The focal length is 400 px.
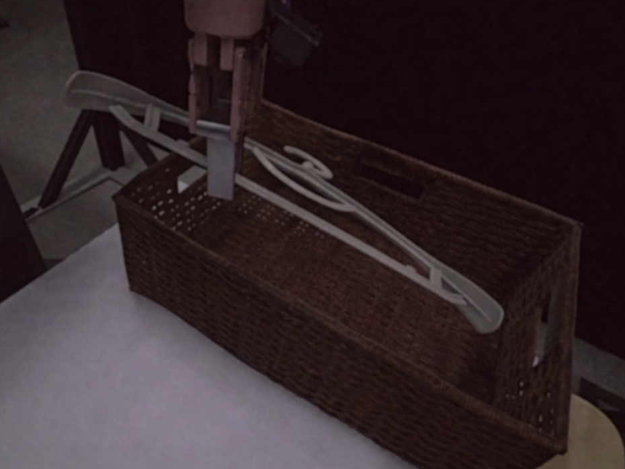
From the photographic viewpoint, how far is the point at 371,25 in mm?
1104

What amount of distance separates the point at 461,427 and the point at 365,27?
1.082 metres

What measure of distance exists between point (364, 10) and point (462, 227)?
839 mm

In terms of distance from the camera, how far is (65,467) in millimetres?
287

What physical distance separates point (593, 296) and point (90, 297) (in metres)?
1.362

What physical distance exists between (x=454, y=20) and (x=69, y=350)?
3.460ft

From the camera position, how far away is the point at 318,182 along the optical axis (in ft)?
1.353

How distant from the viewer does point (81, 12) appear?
114.7 centimetres

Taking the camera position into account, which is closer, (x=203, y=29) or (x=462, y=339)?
(x=203, y=29)

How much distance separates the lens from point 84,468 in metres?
0.289

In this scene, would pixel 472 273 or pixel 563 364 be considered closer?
pixel 563 364

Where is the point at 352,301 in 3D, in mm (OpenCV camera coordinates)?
(43, 75, 448)

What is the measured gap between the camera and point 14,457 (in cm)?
28.4

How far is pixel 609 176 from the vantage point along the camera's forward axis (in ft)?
3.480

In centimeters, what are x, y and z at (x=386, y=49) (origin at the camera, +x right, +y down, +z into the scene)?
(19.1, -49.1, 111.1)

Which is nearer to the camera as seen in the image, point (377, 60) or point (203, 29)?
point (203, 29)

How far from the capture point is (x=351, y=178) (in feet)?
1.695

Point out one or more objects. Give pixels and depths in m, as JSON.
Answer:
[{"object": "plastic clothes hanger", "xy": [475, 300], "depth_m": 0.393}]
